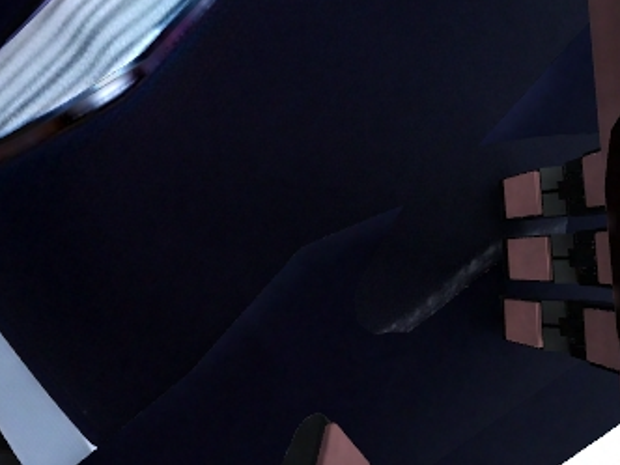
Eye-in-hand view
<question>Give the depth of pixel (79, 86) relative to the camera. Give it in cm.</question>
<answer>15.4</answer>
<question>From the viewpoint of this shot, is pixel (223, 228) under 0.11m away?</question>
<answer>no</answer>
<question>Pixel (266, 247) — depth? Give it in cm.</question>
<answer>17.2</answer>
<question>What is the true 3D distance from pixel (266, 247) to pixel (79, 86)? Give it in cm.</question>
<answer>13.3</answer>
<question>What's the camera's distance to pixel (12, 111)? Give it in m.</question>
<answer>0.149</answer>
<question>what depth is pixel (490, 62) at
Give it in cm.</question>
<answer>19.1</answer>
